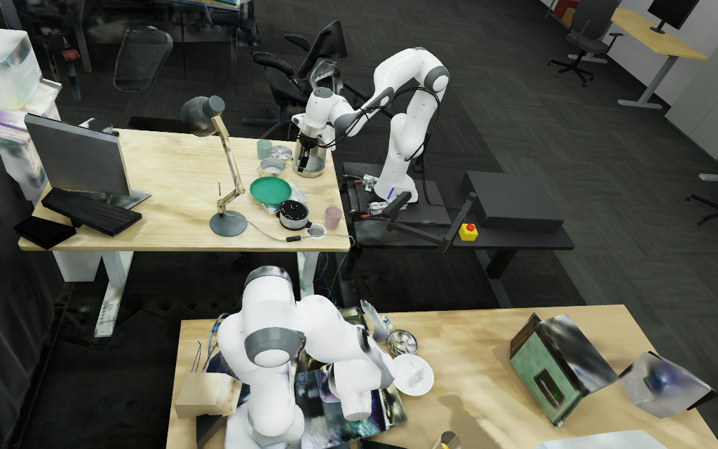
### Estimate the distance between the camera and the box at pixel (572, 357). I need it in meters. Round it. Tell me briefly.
Close to 1.5 meters.

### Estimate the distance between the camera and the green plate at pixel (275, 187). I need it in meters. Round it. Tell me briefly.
Close to 2.0 meters.

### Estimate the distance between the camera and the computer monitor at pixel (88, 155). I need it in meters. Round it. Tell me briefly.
Close to 1.6 meters.

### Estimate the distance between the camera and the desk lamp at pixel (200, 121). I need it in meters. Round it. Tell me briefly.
Close to 1.6 meters.

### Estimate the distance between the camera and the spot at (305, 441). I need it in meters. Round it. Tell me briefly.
Close to 1.3 meters.

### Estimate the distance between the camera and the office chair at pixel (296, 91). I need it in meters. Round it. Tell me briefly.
Close to 3.3 meters.

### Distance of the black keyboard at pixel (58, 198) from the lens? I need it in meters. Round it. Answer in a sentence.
The camera is 1.6 meters from the black keyboard at pixel (58, 198).

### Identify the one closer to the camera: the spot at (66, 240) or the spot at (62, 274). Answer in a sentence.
I'd say the spot at (66, 240).

